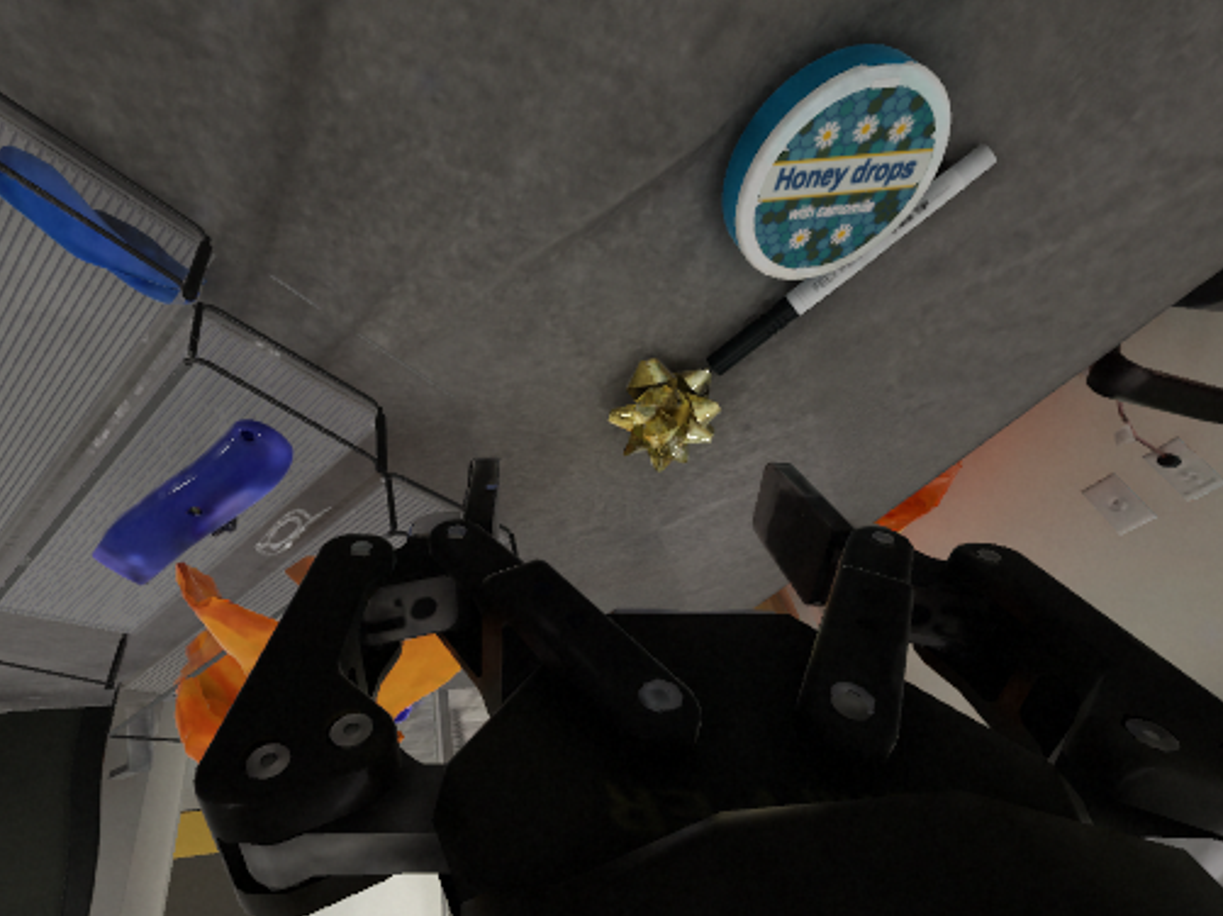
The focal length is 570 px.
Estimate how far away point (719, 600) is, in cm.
57.9
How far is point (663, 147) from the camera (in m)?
0.20
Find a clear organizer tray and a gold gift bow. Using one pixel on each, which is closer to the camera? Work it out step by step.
Clear organizer tray: pixel (8, 330), depth ~ 21.9 cm
Gold gift bow: pixel (676, 417), depth ~ 31.1 cm
Depths: 21.9 < 31.1
Answer: clear organizer tray
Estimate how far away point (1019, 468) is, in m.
1.42
